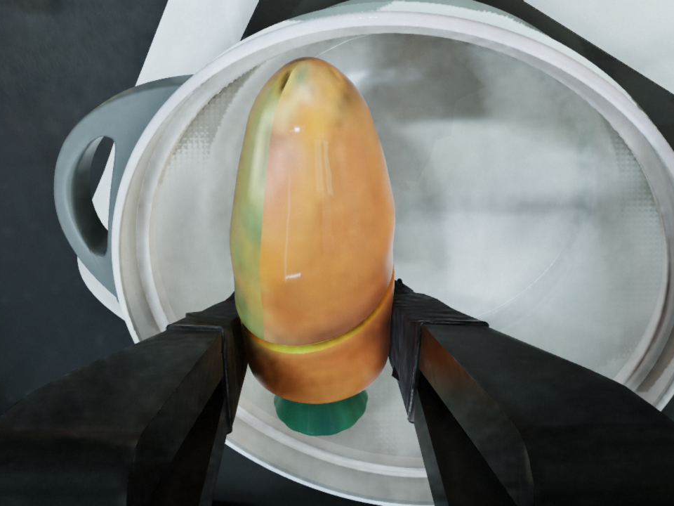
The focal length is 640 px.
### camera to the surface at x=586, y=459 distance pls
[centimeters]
Around 7 cm.

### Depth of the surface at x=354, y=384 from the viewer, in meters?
Depth: 0.13 m.

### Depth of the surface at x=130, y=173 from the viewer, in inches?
The depth is 5 in.

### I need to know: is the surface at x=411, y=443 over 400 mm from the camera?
no

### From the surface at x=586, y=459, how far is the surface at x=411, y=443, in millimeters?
About 98 mm.

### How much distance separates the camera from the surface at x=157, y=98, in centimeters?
It's roughly 12 cm from the lens.

